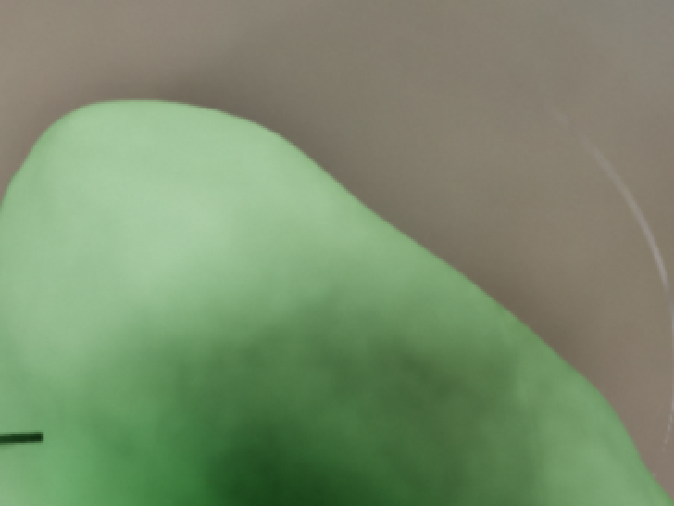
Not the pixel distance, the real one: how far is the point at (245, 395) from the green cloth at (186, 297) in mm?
10
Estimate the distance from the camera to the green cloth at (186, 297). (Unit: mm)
60
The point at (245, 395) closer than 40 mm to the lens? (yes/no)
No
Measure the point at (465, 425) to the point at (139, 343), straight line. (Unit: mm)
29
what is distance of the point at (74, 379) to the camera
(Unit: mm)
61
